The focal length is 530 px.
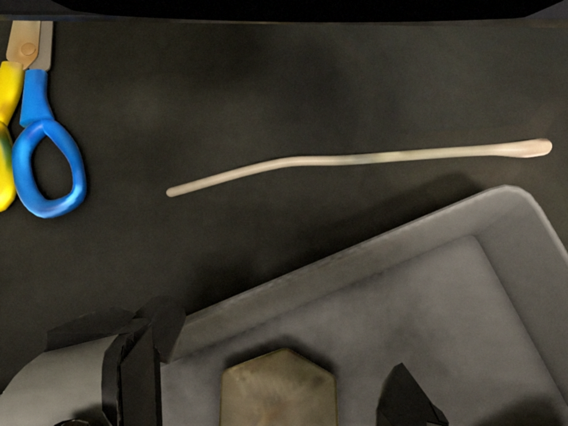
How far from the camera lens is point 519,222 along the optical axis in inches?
6.84

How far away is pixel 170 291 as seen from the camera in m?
0.198

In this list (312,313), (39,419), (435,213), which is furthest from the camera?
(312,313)

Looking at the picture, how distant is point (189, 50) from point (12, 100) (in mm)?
74

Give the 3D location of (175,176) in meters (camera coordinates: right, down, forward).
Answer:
(-0.043, -0.015, 0.211)

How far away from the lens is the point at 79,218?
8.12 inches

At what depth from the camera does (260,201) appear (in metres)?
0.208

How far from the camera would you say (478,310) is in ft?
0.632

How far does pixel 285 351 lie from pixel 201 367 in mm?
31

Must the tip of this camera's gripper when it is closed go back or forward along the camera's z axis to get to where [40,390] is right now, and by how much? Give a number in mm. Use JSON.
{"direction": "back", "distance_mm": 49}

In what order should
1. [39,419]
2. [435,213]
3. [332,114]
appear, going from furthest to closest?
[332,114] > [435,213] > [39,419]

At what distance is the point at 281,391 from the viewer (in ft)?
0.584

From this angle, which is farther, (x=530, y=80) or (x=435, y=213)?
(x=530, y=80)

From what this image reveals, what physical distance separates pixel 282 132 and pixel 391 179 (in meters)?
0.048

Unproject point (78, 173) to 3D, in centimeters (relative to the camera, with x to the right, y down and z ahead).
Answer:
(-7.9, -1.5, 20.3)

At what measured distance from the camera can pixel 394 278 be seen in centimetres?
19.6

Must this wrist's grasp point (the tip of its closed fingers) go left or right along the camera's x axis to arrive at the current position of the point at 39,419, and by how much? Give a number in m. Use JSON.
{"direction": "left", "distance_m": 0.039}

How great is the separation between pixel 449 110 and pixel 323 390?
0.403ft

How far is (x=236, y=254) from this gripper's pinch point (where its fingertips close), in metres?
0.073

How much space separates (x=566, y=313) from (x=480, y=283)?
33mm

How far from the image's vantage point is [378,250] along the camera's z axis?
16.9 cm

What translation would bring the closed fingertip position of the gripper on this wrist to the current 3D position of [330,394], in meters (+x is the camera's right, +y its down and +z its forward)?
(0.017, 0.014, 0.039)

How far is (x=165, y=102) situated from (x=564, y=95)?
16.6cm

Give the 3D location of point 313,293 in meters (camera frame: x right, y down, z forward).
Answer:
(0.010, 0.028, 0.183)

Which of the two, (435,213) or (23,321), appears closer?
(435,213)

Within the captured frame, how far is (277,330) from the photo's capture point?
0.191 meters

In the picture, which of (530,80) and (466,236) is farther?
(530,80)
